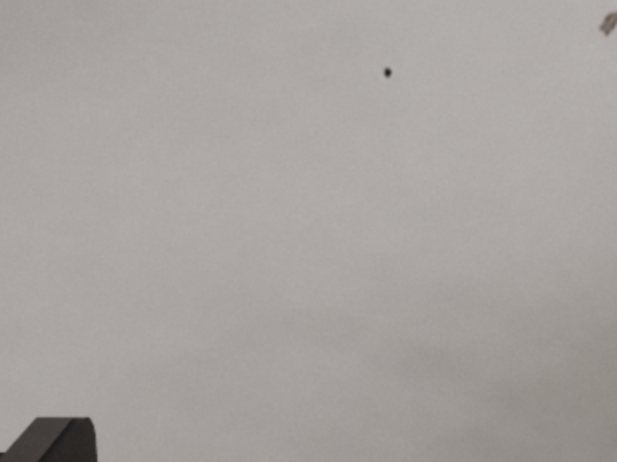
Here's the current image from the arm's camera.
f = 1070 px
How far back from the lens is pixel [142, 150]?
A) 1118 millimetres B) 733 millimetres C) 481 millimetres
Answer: C
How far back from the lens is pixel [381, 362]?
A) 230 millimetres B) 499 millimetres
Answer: B
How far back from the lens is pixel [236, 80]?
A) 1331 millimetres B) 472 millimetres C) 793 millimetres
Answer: B
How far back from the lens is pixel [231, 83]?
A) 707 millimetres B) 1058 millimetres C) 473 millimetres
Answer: C
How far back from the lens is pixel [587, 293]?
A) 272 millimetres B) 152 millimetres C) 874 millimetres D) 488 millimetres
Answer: D
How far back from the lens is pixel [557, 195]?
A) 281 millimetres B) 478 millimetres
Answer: B
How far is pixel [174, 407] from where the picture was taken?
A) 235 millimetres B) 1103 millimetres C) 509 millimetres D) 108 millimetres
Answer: C
